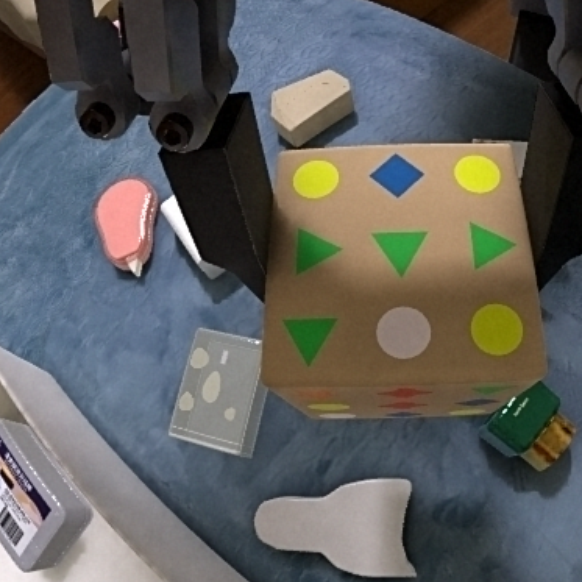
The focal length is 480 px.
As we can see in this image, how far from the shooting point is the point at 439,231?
95mm

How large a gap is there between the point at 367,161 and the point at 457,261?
3.1 centimetres

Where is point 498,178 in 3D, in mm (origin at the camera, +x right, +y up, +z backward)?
(45, 25, -96)

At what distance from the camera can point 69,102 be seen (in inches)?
17.02

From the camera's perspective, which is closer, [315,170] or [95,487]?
[315,170]

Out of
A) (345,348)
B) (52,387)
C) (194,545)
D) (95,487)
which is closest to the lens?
(345,348)

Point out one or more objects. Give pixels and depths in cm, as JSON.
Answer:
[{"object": "patterned cube", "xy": [443, 291], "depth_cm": 9.0}, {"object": "pink correction tape", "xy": [120, 242], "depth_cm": 32.8}, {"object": "floss pick box", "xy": [31, 523], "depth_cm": 24.4}, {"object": "translucent container", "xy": [209, 390], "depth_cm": 25.9}]

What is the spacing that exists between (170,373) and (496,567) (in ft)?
0.750

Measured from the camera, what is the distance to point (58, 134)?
41.5 cm

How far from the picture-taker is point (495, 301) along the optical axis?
0.284ft

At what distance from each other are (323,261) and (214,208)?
0.025 meters

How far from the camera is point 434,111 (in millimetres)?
340

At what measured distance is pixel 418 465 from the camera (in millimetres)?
250

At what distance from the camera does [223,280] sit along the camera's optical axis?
317 mm

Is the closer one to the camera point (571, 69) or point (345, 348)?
point (571, 69)

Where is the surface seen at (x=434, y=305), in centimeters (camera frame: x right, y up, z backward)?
(2.7, -0.3, -8.9)

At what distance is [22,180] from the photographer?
15.85 inches
